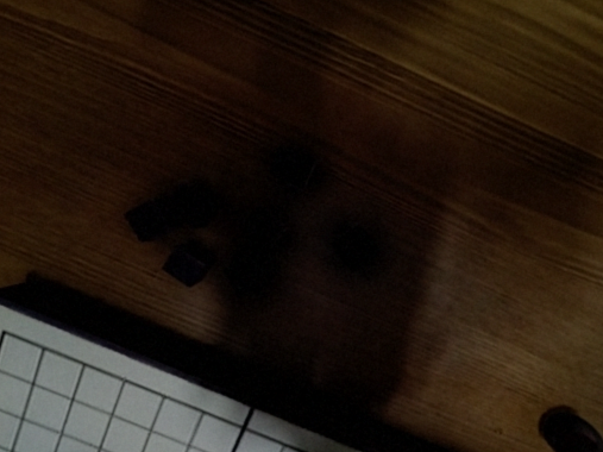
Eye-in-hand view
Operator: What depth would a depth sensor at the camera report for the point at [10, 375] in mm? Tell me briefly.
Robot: Looks like 91 millimetres.
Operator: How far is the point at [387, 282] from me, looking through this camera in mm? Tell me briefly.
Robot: Roughly 97 millimetres.
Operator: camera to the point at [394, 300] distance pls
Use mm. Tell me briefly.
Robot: Roughly 97 millimetres.
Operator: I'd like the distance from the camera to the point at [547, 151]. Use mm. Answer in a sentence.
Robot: It's roughly 92 millimetres from the lens.
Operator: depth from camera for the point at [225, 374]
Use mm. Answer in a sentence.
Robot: I'd say 93 millimetres.
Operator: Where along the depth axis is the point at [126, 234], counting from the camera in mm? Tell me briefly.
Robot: 103 millimetres.
